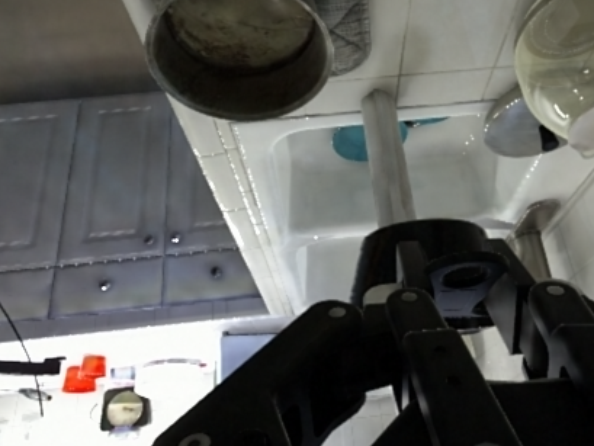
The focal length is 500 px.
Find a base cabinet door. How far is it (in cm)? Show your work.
Position in the image: (118, 132)
Edges: (69, 178), (168, 182)
Span in the image = √((168 − 69)² + (182 − 178)²) = 99 px
Actual span ≈ 30.9 cm
Distance = focal length × actual span / span in the image = 500 × 30.9 / 99 = 156.1 cm
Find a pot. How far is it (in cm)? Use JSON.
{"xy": [230, 6], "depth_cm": 45.7}
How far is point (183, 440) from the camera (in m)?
0.082
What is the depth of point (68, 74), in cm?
169.5
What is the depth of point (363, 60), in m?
0.538
